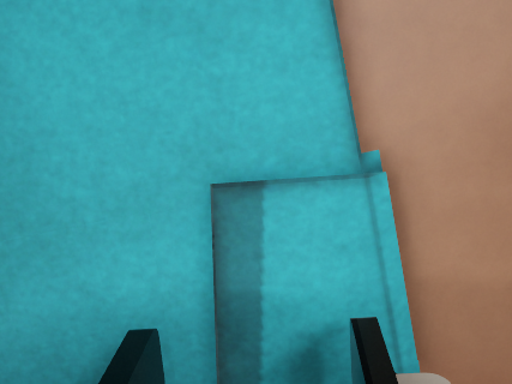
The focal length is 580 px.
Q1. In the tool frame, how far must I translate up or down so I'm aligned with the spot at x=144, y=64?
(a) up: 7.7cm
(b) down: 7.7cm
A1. a

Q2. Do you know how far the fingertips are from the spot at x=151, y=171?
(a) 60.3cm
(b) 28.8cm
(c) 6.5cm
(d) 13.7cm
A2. c

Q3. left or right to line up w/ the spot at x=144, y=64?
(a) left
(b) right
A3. a

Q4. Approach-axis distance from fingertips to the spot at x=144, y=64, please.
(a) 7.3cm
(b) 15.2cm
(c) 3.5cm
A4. c

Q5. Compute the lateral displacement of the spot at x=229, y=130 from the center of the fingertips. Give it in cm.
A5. left: 1.0cm

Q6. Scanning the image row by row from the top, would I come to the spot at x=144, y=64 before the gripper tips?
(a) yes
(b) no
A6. a

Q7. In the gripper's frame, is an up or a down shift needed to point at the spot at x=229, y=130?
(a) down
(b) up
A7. b

